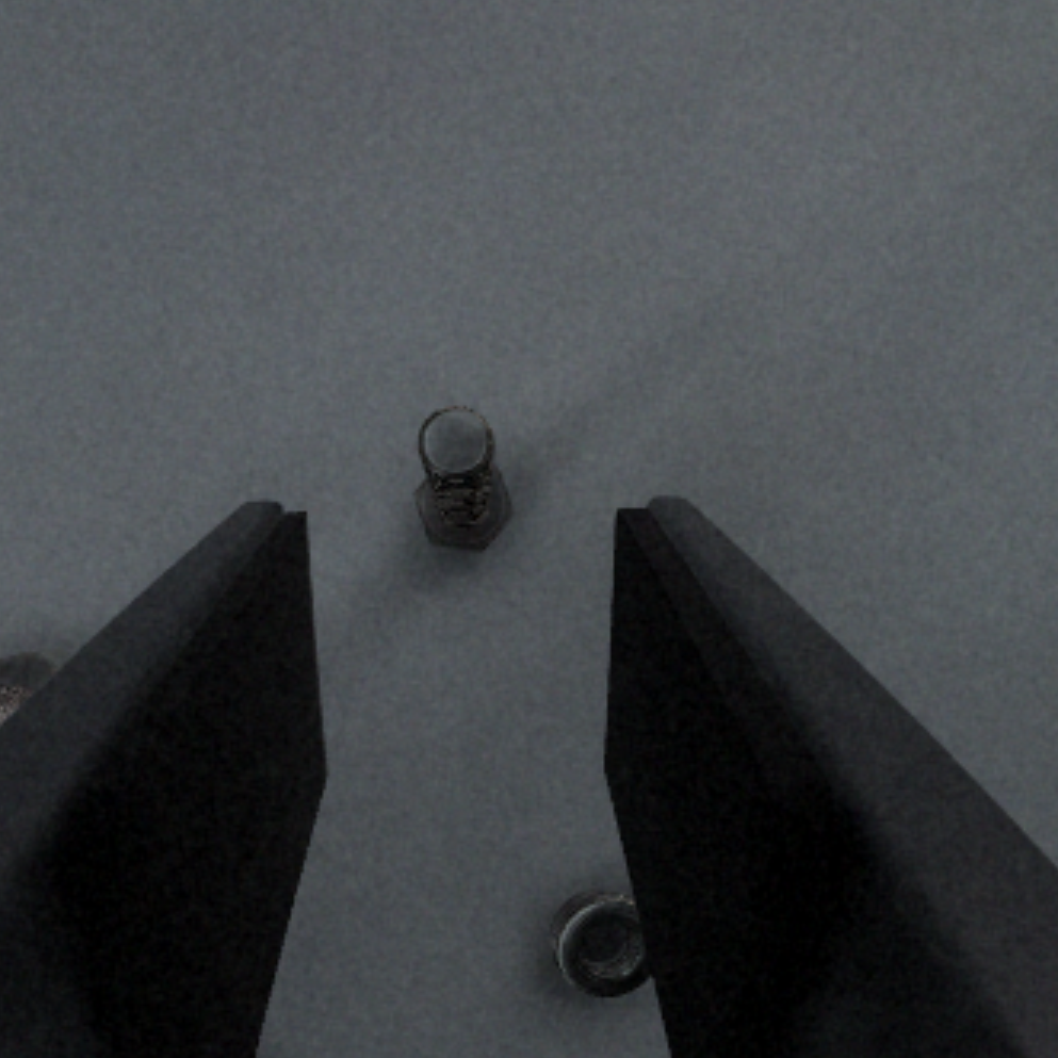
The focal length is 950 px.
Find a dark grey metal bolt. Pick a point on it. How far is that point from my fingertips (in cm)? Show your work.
Where the fingertips would meet: at (466, 646), depth: about 9.3 cm
Dark grey metal bolt: at (445, 439), depth: about 11.5 cm
Forward = object depth - fingertip depth = 11.5 - 9.3 = 2.2 cm
Right of the fingertips: about -0.4 cm
Down from the fingertips: about -2.6 cm
Total distance = sqrt(forward^2 + right^2 + down^2) = sqrt(2.2^2 + (-0.4)^2 + (-2.6)^2) = 3.4 cm
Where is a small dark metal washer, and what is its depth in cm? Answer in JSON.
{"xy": [612, 909], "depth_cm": 16.8}
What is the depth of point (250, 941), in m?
0.061
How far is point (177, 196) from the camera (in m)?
0.172
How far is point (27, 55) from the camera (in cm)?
17.0
